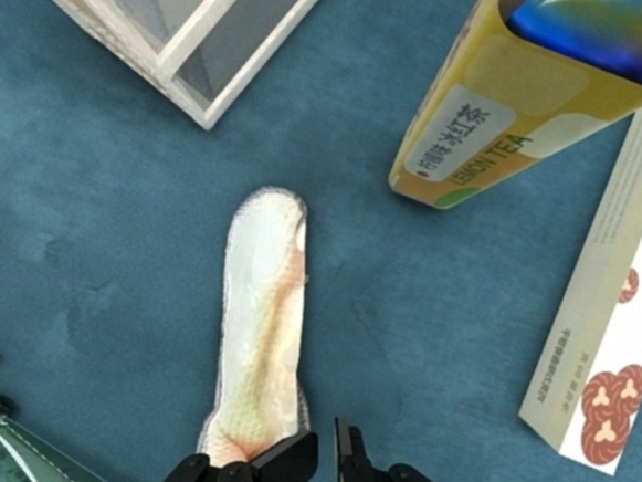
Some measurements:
If I'm looking through this camera, how far away is the cream cloth seen at (271, 409)?
(a) 361 mm
(b) 210 mm
b
What's the camera depth reading for the surface at (591, 296)?
(a) 52 mm
(b) 104 mm
(c) 207 mm
c
Identify whichever of the surface at (271, 365) and the surface at (443, 133) lies farther from the camera.
(a) the surface at (271, 365)
(b) the surface at (443, 133)
a
Determine whether the surface at (297, 19) is located at a distance greater than 400 mm from the camera.
(a) Yes
(b) No
b
camera to the surface at (218, 431) distance pls
(a) 813 mm
(b) 216 mm
(c) 419 mm
(d) 111 mm
b
Please tell me the depth of the surface at (338, 420) as seen from the camera.
(a) 154 mm
(b) 660 mm
(c) 319 mm
(d) 1364 mm
a
Quick one: depth of the surface at (562, 103)?
(a) 529 mm
(b) 94 mm
(c) 167 mm
(d) 297 mm
b
how far apart the surface at (443, 133) and the cream cloth seen at (271, 409)
(a) 206 mm
(b) 119 mm
a
